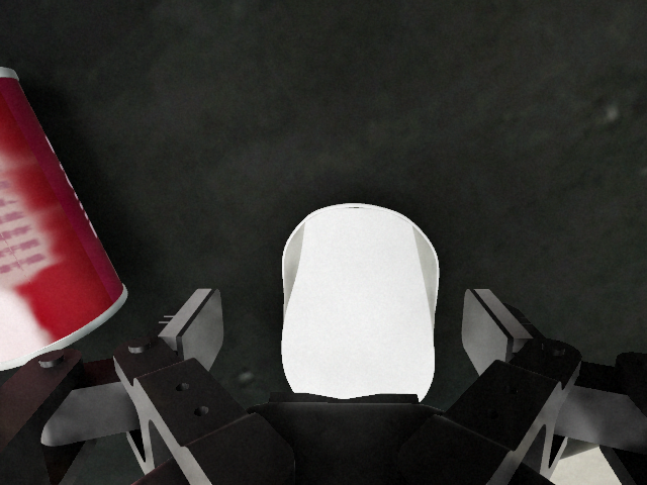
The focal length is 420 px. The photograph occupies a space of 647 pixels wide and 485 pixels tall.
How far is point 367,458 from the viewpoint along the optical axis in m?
0.071

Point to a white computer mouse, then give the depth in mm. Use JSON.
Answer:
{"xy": [366, 254], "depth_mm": 145}

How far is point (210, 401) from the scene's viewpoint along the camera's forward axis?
7.6 cm

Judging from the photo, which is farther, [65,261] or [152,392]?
[65,261]

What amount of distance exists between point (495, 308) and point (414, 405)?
5.5 centimetres

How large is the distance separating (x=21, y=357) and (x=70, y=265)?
0.106ft

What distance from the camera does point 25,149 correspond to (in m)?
0.132

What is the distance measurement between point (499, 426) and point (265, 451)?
38 millimetres

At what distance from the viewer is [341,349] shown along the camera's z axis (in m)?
0.148

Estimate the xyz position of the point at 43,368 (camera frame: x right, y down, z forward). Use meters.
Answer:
(-0.064, 0.029, 0.096)

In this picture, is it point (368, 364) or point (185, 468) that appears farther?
point (368, 364)

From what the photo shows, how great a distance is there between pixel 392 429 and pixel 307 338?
0.076m

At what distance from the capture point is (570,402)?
97mm

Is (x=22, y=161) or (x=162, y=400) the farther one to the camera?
(x=22, y=161)

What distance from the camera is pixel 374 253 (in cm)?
14.5

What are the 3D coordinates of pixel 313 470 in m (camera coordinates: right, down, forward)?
(-0.002, 0.037, 0.068)

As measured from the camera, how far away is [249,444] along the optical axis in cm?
6.3

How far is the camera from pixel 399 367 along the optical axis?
0.507ft
